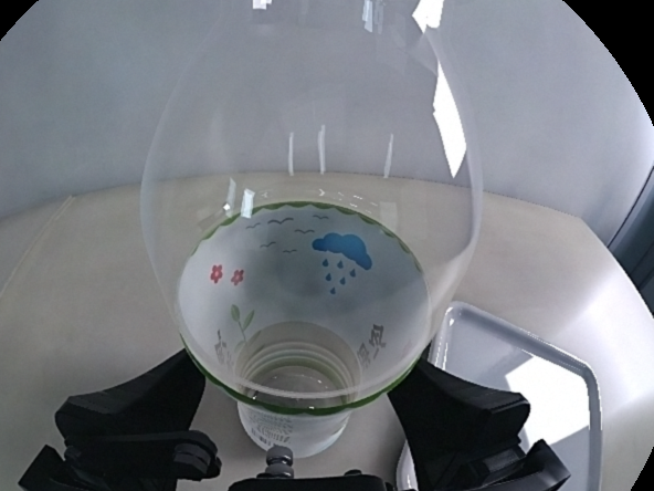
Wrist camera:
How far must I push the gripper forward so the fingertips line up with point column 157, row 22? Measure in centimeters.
20.3
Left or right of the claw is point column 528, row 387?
right
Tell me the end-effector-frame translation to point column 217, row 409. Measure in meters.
0.056 left, 0.064 down and 0.034 forward
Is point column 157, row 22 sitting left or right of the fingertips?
left
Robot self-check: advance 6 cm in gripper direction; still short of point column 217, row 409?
No.
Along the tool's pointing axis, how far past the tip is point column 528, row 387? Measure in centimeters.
2.8
